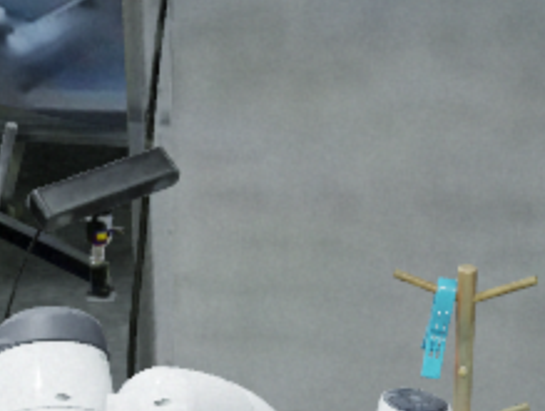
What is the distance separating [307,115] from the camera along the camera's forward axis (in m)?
3.275

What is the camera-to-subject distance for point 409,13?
320.7 cm

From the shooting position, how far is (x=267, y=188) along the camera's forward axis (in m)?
3.326

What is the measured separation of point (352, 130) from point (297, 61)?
0.141m

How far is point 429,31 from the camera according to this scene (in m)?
3.219

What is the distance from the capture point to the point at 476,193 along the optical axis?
3.335 metres

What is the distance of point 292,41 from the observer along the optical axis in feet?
10.573

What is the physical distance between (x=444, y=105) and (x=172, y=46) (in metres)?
0.420

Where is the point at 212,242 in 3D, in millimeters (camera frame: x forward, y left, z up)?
(3365, 93, -58)

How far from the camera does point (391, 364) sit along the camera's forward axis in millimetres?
3464

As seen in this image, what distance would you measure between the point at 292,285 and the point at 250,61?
38.4 centimetres

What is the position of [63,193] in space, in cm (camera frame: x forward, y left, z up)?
(233.3, 22.5, 1.3)

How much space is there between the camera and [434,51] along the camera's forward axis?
3.233 meters

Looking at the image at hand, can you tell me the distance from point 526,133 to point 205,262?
1.770 feet

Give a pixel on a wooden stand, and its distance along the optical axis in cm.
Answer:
(466, 315), 258.5 cm
